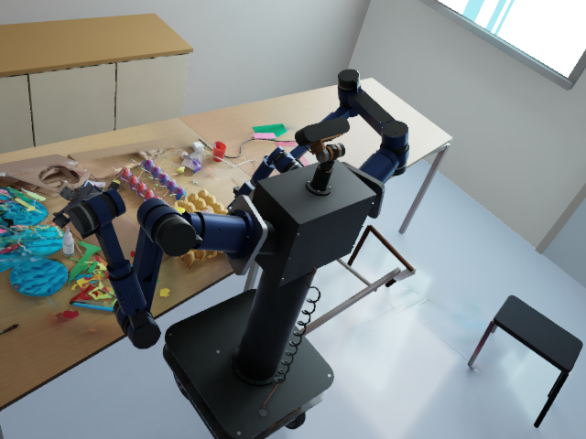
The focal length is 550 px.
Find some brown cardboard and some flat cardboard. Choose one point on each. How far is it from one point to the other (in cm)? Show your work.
Brown cardboard: pixel (48, 172), depth: about 200.5 cm
Flat cardboard: pixel (96, 165), depth: about 215.6 cm
Difference across the image: about 13.0 cm
Depth difference = 215.6 - 200.5 = 15.1 cm
Distance = sqrt(difference across the image^2 + depth difference^2) = sqrt(13.0^2 + 15.1^2) = 19.9 cm
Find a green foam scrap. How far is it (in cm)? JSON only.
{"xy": [73, 273], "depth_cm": 175.2}
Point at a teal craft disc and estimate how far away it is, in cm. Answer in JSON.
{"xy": [27, 208], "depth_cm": 189.5}
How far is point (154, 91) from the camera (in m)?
2.826
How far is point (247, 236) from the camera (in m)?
1.376
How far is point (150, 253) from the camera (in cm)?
135.8
